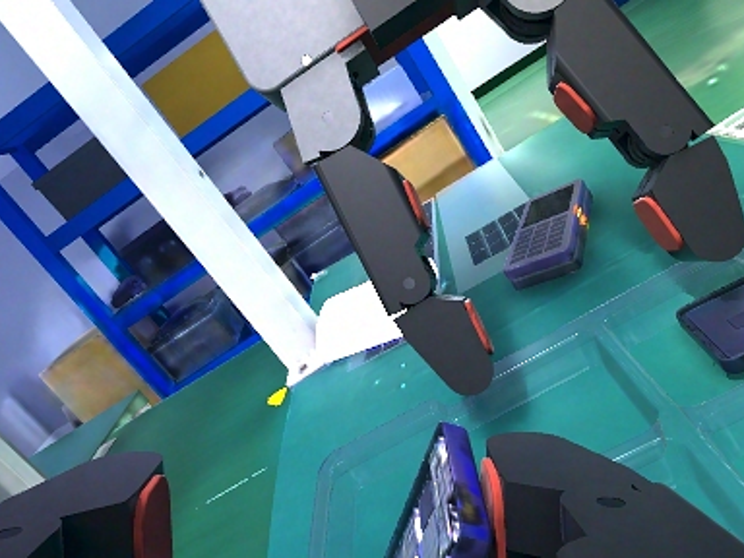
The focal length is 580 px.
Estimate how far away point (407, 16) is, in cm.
27.6
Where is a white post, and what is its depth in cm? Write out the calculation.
Location: (254, 289)
Opposite edges: (142, 193), (191, 155)
Span in the image = √((191 - 142)² + (193 - 155)²) = 62 px
Physical span ≈ 5.6 cm
Depth = focal length × physical span / span in the image = 580 × 5.6 / 62 = 52.4 cm
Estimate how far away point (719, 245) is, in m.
0.27
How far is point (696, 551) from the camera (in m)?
0.10
